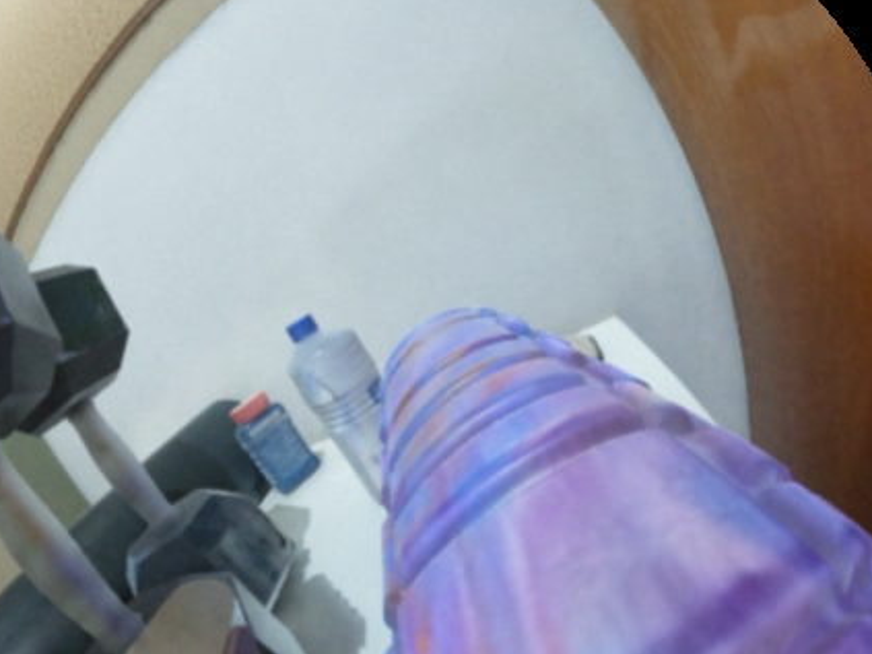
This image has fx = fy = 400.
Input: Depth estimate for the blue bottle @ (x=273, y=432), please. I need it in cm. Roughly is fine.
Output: Somewhere near 48 cm.
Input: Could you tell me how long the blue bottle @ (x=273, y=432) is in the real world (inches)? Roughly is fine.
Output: Estimated 4 in.
